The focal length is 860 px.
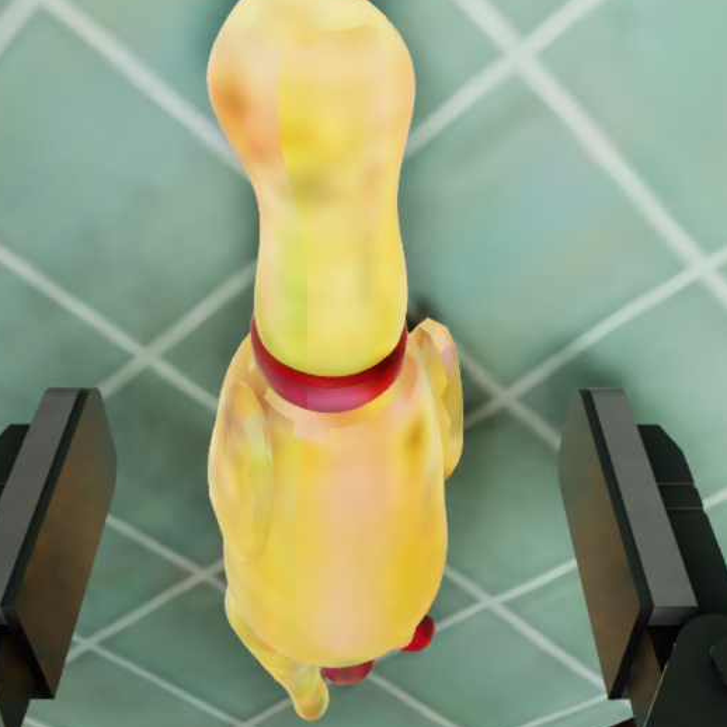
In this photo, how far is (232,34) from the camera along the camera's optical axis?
88 millimetres

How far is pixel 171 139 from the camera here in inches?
4.62

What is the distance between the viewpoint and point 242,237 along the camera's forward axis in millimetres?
128

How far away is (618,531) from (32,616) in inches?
2.86

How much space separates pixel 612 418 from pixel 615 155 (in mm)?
37

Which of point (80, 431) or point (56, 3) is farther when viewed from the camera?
point (80, 431)

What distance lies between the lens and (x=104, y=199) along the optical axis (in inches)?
4.88

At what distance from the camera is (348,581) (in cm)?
12.4

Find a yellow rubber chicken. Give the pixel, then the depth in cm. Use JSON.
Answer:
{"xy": [305, 525], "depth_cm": 11.7}

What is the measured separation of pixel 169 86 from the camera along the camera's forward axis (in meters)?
0.11

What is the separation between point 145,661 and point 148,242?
118 mm

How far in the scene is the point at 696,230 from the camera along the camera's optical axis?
12.7 centimetres

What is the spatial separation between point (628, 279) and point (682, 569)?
0.05 metres

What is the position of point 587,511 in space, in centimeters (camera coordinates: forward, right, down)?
(12.6, 3.2, 2.0)

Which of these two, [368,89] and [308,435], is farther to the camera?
[308,435]

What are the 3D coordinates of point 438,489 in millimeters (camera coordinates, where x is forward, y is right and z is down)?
(127, 11, 18)

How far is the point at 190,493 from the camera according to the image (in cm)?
16.8
